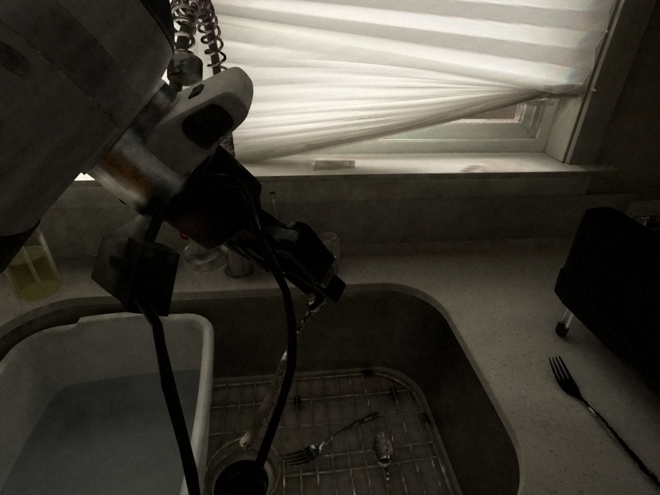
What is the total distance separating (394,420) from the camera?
743mm

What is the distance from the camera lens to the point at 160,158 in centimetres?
25.7

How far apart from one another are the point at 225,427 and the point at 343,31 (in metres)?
0.71

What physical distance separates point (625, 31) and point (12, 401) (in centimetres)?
114.3

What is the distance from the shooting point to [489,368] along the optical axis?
55.4 cm

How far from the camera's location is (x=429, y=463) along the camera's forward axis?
67.0cm

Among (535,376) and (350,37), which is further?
(350,37)

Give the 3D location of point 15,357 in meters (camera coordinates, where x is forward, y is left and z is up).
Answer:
(0.606, 0.482, -0.169)

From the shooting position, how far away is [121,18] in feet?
0.53

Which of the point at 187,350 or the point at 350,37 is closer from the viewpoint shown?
the point at 350,37

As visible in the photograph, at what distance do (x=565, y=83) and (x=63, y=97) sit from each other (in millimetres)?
824

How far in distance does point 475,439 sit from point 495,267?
327 millimetres

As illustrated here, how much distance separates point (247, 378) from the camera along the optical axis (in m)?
0.80

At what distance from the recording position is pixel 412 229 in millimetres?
823

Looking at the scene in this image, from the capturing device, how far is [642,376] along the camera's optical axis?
47.5 centimetres

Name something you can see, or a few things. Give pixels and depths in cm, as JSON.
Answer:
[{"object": "dish rack", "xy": [584, 309], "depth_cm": 55.4}, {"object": "sink grid", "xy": [296, 402], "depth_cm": 74.9}, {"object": "spoon", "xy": [381, 450], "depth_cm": 66.3}, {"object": "fork", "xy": [569, 389], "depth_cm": 52.4}]

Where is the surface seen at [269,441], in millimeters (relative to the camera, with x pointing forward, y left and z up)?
(177, 27, -87)

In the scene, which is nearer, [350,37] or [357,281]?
[350,37]
